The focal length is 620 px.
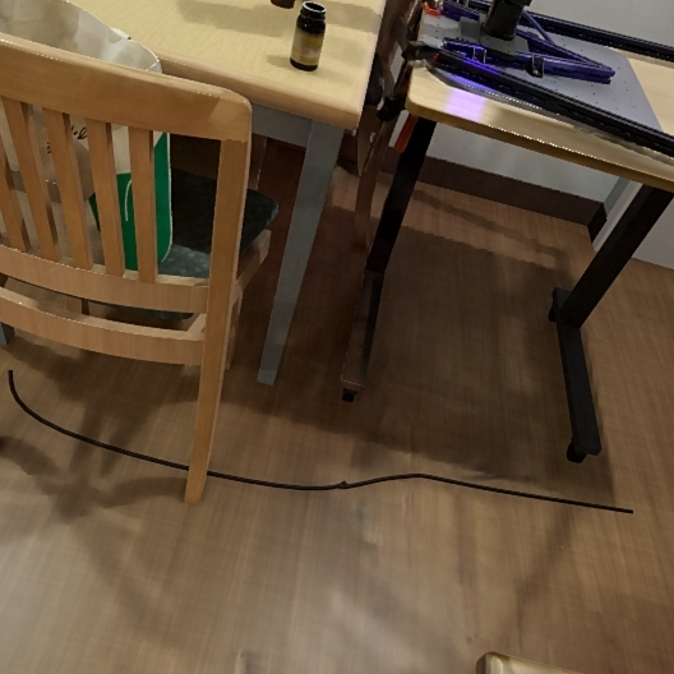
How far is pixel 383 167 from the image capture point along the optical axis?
97.24 inches

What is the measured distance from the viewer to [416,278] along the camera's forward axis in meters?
2.034

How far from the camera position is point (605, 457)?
1.656 metres

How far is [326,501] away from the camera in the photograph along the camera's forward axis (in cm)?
135.5

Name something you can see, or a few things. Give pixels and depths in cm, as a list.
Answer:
- dark brown bottle (310, 33): 99.4 cm
- chair (226, 230): 82.8 cm

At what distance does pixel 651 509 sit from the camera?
5.120 feet

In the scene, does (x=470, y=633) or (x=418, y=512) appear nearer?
(x=470, y=633)

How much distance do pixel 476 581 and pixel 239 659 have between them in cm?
53.0

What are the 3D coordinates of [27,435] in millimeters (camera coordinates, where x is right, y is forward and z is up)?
(-660, 1299, -212)

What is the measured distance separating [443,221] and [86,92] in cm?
178.8

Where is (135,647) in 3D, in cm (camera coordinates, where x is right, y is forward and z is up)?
(-35.5, 104.8, -54.8)

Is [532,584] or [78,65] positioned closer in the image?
[78,65]

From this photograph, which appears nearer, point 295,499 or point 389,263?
point 295,499

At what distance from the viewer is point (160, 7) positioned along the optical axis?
1.083m

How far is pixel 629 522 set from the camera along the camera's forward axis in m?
1.514

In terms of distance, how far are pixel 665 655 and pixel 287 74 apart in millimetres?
1359

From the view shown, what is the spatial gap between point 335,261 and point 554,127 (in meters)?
0.973

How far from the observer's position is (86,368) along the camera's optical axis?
4.804 feet
